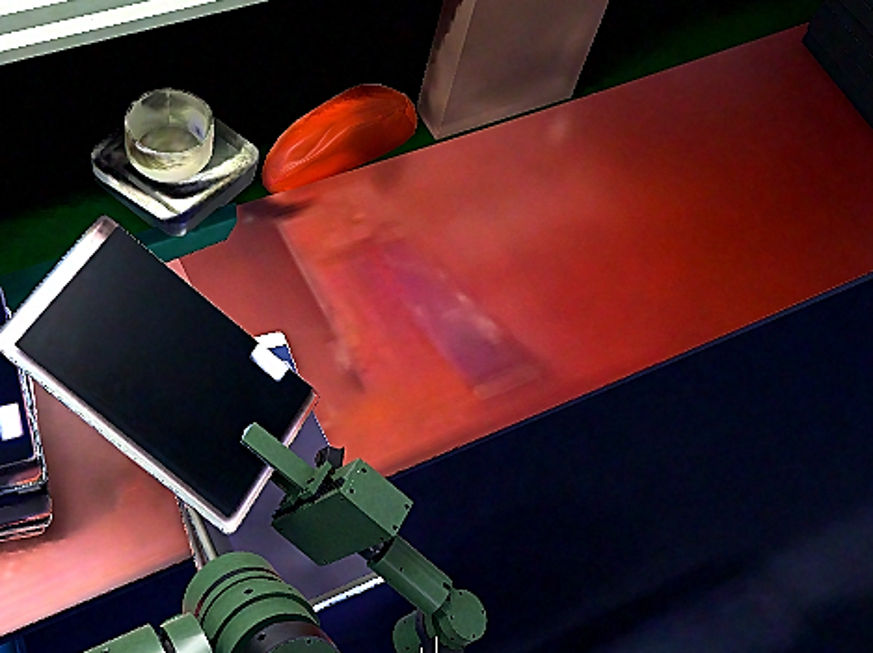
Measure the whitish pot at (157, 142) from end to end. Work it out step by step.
Real span ≈ 17.6 cm
Edges: (124, 119), (222, 206)
Apparent span = √((222 − 124)² + (206 − 119)²) = 131 px
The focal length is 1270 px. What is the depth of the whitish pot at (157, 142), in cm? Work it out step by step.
Distance from the camera = focal length × real span ÷ apparent span = 1270 × 17.6 ÷ 131 = 170.6 cm
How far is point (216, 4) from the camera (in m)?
1.41
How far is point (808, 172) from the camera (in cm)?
188.4
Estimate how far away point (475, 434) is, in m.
1.55
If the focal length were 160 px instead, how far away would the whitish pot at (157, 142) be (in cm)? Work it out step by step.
Distance from the camera = focal length × real span ÷ apparent span = 160 × 17.6 ÷ 131 = 21.5 cm
